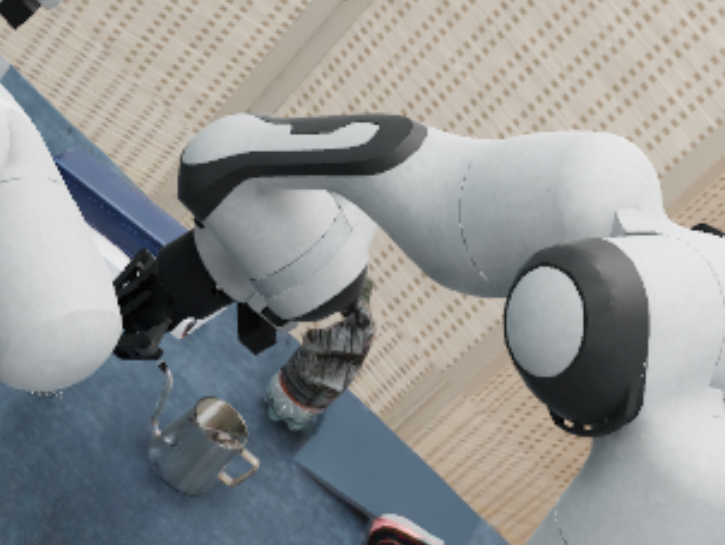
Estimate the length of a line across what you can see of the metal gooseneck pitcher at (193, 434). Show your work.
Physical size ≈ 10.0 cm
Endpoints: (163, 481), (218, 398)
Size in the image = sqrt((218 - 163)^2 + (481 - 398)^2) = 100 px
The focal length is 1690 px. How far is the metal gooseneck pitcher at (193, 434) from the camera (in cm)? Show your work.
Depth = focal length * physical size / size in the image = 1690 * 10.0 / 100 = 169.0 cm
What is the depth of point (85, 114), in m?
2.501
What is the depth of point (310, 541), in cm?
178.4
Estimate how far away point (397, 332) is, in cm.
246.1
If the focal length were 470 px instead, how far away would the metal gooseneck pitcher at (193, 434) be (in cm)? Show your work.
Depth = focal length * physical size / size in the image = 470 * 10.0 / 100 = 47.0 cm
